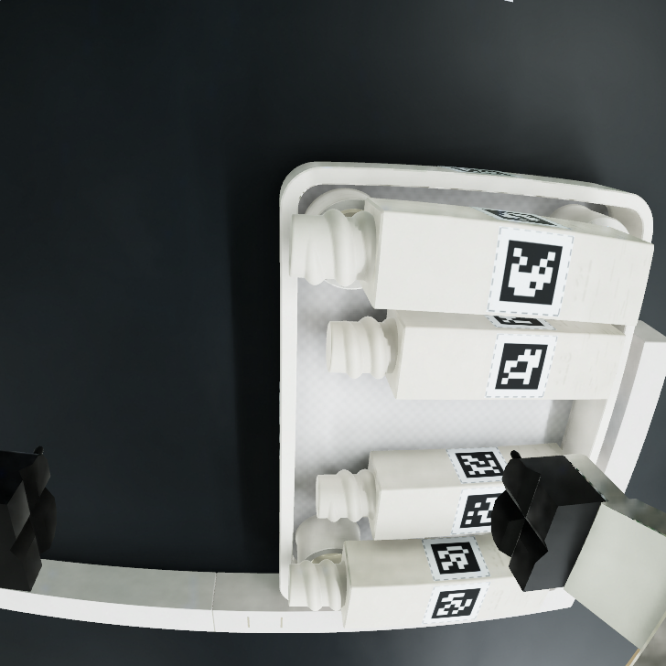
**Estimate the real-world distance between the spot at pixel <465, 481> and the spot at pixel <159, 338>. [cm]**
approx. 14.8 cm

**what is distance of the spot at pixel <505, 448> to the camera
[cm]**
approx. 24.9 cm

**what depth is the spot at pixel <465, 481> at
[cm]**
approx. 22.3 cm

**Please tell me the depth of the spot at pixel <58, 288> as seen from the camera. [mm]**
approx. 208 mm

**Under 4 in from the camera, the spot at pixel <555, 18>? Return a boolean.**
false

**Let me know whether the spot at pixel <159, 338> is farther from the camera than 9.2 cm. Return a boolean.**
true

